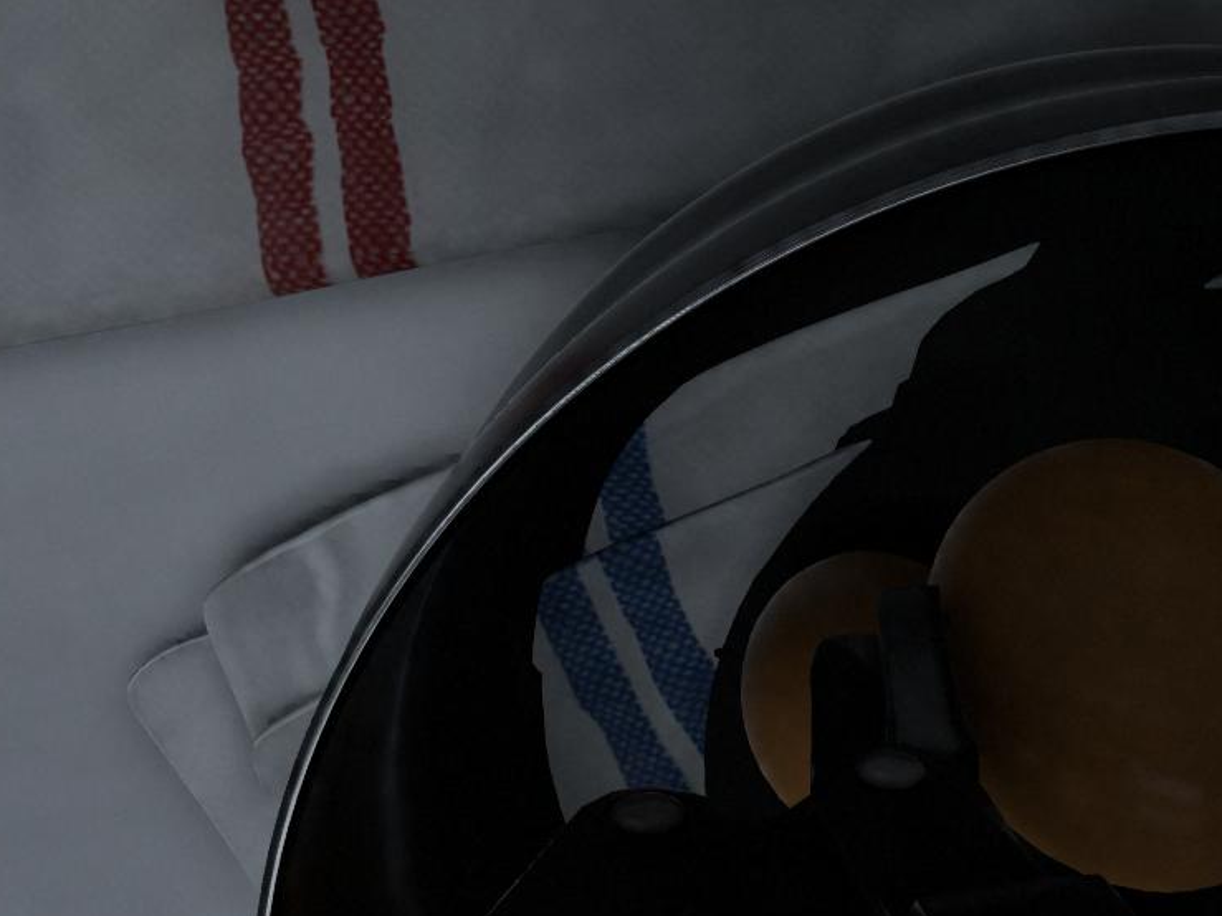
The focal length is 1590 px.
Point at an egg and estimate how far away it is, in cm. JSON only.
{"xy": [1161, 637], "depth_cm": 14.2}
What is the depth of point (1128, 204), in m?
0.26
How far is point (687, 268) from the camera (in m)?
0.17
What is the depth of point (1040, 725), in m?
0.14
